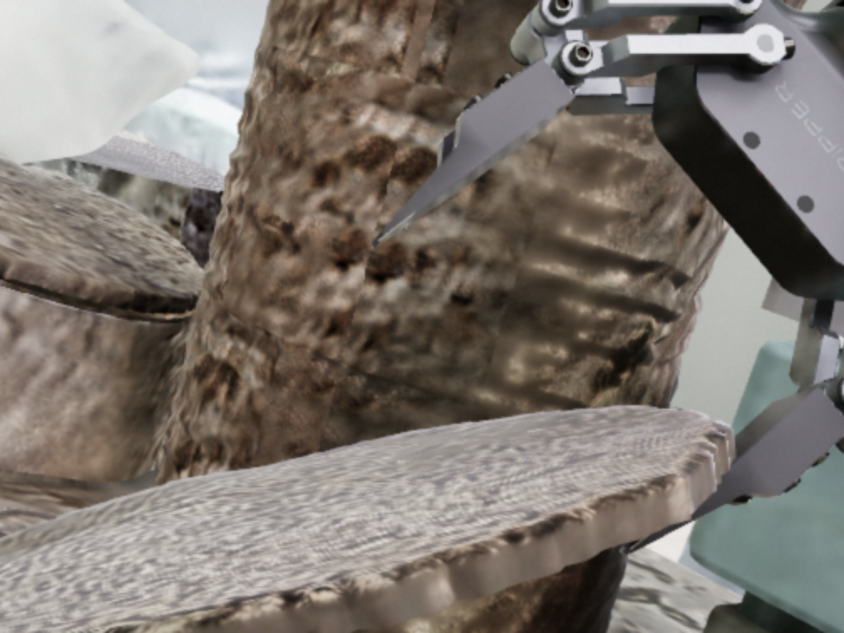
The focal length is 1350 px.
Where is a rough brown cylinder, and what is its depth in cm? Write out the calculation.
Pixel: (250, 245)
Edge pixels: (214, 232), (681, 360)
Size in pixels = sqrt((681 - 214)^2 + (360 - 232)^2) = 484 px
Real size: about 18.6 cm
Depth = focal length * real size / size in pixels = 1350 * 18.6 / 484 = 51.9 cm
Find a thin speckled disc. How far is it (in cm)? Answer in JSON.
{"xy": [583, 466], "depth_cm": 29.9}
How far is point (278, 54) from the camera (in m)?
0.512
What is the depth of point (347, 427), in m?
0.482
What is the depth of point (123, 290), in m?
0.602
